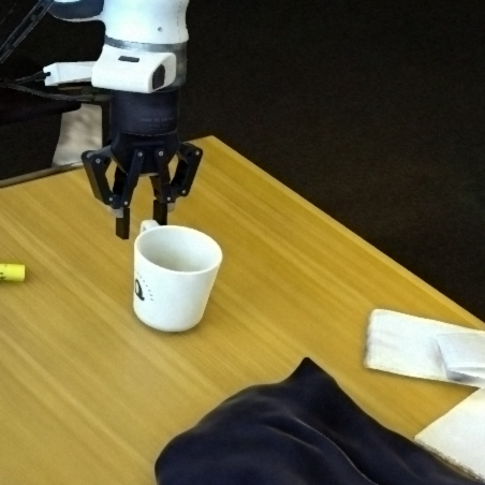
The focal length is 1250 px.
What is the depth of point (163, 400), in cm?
130.0
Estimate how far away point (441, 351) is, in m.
1.46
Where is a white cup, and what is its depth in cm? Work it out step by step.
Location: (164, 281)
Opposite edges: (151, 327), (186, 227)
Size in the image = sqrt((186 - 151)^2 + (327 - 227)^2) = 106 px
Real size: about 12.0 cm
Depth = focal length * real size / size in the image = 1250 * 12.0 / 106 = 141.5 cm
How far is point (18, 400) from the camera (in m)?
1.25
